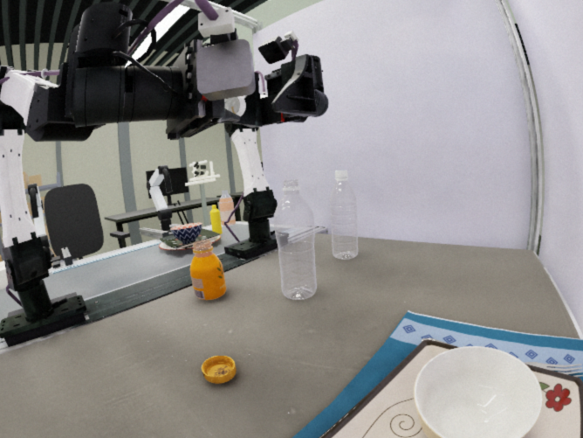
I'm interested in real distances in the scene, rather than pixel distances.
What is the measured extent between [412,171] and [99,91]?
801mm

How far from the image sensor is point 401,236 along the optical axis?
80.6 cm

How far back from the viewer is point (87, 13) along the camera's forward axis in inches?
5.23

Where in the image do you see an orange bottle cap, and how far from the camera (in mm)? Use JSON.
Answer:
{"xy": [217, 367], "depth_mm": 270}

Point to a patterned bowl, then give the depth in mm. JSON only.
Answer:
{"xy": [195, 228], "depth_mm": 787}

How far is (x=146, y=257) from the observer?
743 mm

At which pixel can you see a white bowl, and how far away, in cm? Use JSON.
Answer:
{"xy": [507, 401], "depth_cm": 12.4}

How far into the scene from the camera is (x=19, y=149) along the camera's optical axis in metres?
0.249

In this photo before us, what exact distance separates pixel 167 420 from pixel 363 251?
0.596m

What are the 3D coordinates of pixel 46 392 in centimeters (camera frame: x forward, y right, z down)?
(16.5, -30.4, 22.0)

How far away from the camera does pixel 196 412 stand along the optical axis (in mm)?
199

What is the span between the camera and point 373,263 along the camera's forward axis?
1.904 ft

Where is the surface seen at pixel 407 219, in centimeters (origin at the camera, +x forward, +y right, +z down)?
(78.6, 37.6, 0.3)

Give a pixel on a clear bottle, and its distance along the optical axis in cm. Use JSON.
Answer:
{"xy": [299, 212], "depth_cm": 41.0}

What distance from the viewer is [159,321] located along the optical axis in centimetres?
37.7

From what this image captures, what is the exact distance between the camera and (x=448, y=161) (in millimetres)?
668

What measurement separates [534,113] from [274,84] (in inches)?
27.54

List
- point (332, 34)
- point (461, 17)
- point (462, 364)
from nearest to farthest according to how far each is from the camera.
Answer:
point (462, 364) < point (461, 17) < point (332, 34)

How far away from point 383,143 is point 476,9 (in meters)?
0.585

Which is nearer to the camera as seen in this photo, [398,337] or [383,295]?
[398,337]

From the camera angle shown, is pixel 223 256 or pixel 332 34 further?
pixel 332 34
